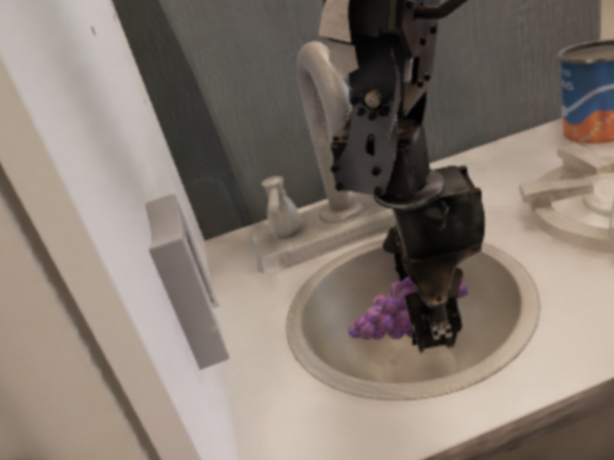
Please report the distance between the lens and the surface at <539, 371>. Use millimeters.
Approximately 266 mm.
How far off is the tap handle at <282, 227> from the surface at <146, 223> in millimeters?
Approximately 192 mm.
Please tell me the depth of the tap handle at <282, 227> as seen from the camera. Use millimeters.
Approximately 414 mm.
Give me the range from the camera to the surface at <528, 102>. Use millimeters.
Approximately 578 mm.
